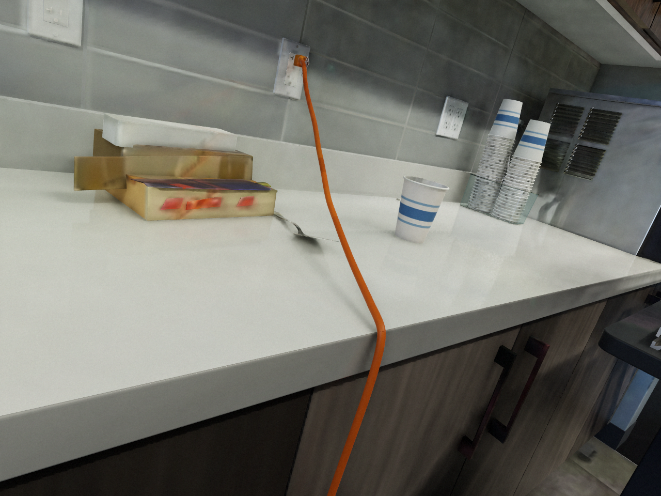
farther from lens, the paper cup at pixel <416, 207> or the clear tray at pixel <491, 194> = The clear tray
the white box at pixel <189, 134> distance from viewpoint = 69 cm
the flat cardboard carton at pixel <116, 160> z-depth = 60 cm
front-most of the spot at <660, 455>, the flat rectangular box at pixel <152, 197> = The flat rectangular box at pixel <152, 197>
measured depth of the cupboard door at pixel <612, 387> = 149 cm
estimated depth of the spot at <660, 378> = 56 cm
camera-to-spot at <506, 179> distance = 132 cm
dist the cupboard door at pixel <612, 387> to the flat cardboard carton at pixel <116, 160> = 170 cm
